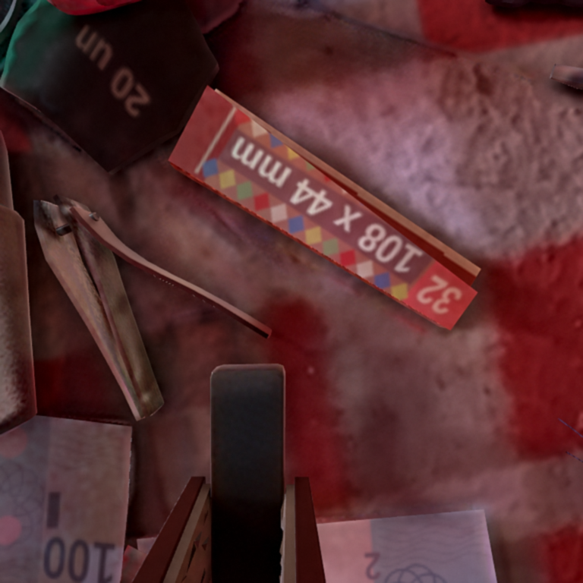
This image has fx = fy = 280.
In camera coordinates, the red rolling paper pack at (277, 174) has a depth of 9 cm.
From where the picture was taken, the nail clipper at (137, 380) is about 8 cm away.
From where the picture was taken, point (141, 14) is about 8 cm away.
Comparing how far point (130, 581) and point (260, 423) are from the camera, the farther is point (130, 581).
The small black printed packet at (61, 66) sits 8 cm from the camera.
